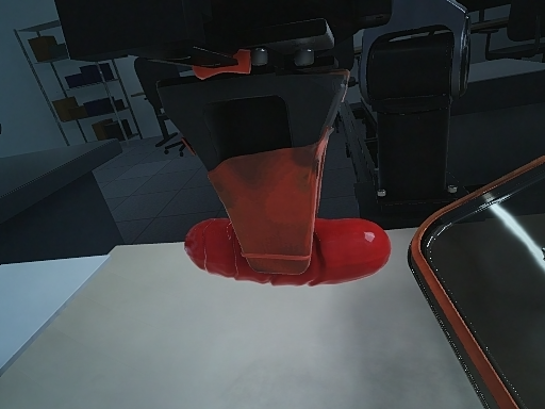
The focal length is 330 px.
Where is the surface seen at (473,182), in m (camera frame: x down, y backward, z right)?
(-0.030, -0.455, 0.279)

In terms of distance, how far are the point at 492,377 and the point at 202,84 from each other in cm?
16.2

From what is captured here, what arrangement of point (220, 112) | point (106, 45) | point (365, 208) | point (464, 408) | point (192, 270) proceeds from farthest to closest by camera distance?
point (365, 208), point (192, 270), point (464, 408), point (220, 112), point (106, 45)

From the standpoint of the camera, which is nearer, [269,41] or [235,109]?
[269,41]

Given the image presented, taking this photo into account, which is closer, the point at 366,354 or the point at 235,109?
the point at 235,109

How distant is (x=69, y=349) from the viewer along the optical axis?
0.945 feet

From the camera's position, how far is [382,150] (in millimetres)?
358

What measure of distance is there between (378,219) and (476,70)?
2.276ft

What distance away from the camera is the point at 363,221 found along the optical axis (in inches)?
5.16

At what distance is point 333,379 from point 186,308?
0.500 ft

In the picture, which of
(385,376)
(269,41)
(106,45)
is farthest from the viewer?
(385,376)

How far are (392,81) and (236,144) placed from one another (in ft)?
0.875

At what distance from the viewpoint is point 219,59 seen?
0.068 m

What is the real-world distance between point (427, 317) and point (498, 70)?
2.523 ft

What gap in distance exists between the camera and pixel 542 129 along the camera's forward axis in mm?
579

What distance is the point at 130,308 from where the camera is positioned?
0.323m

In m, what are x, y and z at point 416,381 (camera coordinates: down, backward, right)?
(0.111, -0.205, 0.090)

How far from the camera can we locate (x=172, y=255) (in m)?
0.399

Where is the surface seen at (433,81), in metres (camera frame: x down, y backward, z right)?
(-0.114, -0.303, 0.149)

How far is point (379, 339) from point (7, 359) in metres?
0.312

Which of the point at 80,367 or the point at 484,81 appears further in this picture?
the point at 484,81

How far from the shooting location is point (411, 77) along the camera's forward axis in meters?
0.310

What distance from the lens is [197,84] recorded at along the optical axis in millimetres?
88
